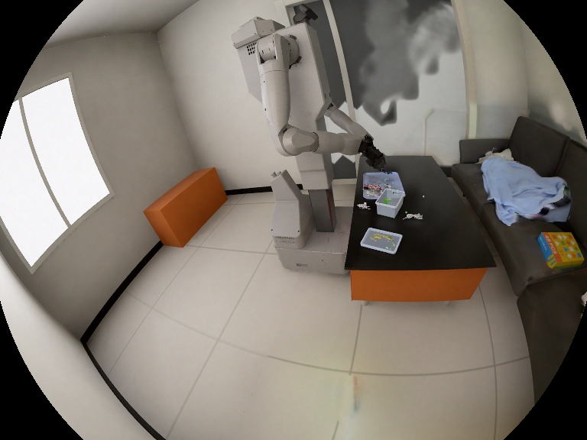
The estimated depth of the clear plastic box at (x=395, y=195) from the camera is 1091 mm.
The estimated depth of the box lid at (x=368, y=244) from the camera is 902 mm.
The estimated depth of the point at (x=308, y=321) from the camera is 1112 mm.
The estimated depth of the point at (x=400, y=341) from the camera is 864 mm.
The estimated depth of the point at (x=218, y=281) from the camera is 1538 mm.
